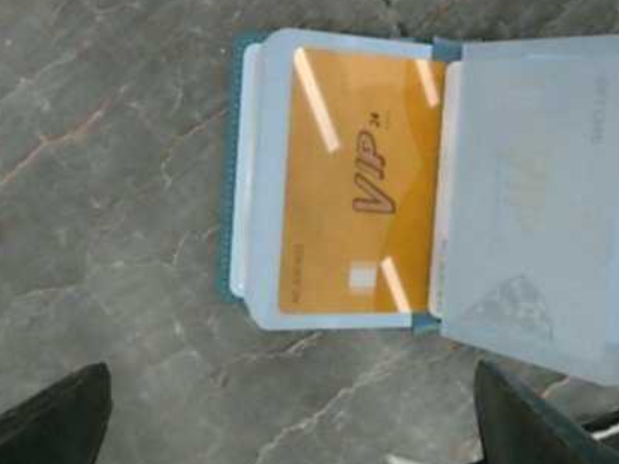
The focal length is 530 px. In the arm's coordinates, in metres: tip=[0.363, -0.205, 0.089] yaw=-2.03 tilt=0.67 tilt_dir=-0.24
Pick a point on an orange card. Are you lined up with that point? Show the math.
Orange card: at (338, 137)
Where the gripper would land if it went straight down: (332, 286)
Gap right in the image ≈ 0.002 m
Gap up in the image ≈ 0.048 m
Image right, in the arm's axes = (cos(yaw), sin(yaw)) = (cos(-2.03), sin(-2.03)) = (-0.443, -0.896)
Image up, in the arm's axes = (-sin(yaw), cos(yaw)) = (0.896, -0.443)
Move = gap right × image right + gap up × image up = 0.002 × (-0.443, -0.896) + 0.048 × (0.896, -0.443) = (0.042, -0.023) m
Goal = tip + move = (0.363, -0.205) + (0.042, -0.023) = (0.405, -0.228) m
Distance to move = √(0.042² + (-0.023)²) = 0.048 m
Lined up (within 0.02 m)? 0.048 ≥ 0.02, so no
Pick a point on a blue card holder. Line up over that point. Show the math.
Blue card holder: at (545, 211)
Where the gripper would land if it went straight down: (332, 286)
Gap right in the image ≈ 0.065 m
Gap up in the image ≈ 0.026 m
Image right, in the arm's axes = (cos(yaw), sin(yaw)) = (cos(-2.03), sin(-2.03)) = (-0.443, -0.896)
Image up, in the arm's axes = (-sin(yaw), cos(yaw)) = (0.896, -0.443)
Move = gap right × image right + gap up × image up = 0.065 × (-0.443, -0.896) + 0.026 × (0.896, -0.443) = (-0.005, -0.070) m
Goal = tip + move = (0.363, -0.205) + (-0.005, -0.070) = (0.358, -0.275) m
Distance to move = √((-0.005)² + (-0.070)²) = 0.070 m
Lined up to begin with (within 0.02 m)? 0.070 ≥ 0.02, so no
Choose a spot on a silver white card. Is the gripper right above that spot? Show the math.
Silver white card: at (439, 271)
Where the gripper would land if it went straight down: (332, 286)
Gap right in the image ≈ 0.034 m
Gap up in the image ≈ 0.003 m
Image right, in the arm's axes = (cos(yaw), sin(yaw)) = (cos(-2.03), sin(-2.03)) = (-0.443, -0.896)
Image up, in the arm's axes = (-sin(yaw), cos(yaw)) = (0.896, -0.443)
Move = gap right × image right + gap up × image up = 0.034 × (-0.443, -0.896) + 0.003 × (0.896, -0.443) = (-0.012, -0.032) m
Goal = tip + move = (0.363, -0.205) + (-0.012, -0.032) = (0.351, -0.237) m
Distance to move = √((-0.012)² + (-0.032)²) = 0.034 m
Lined up (within 0.02 m)? 0.034 ≥ 0.02, so no
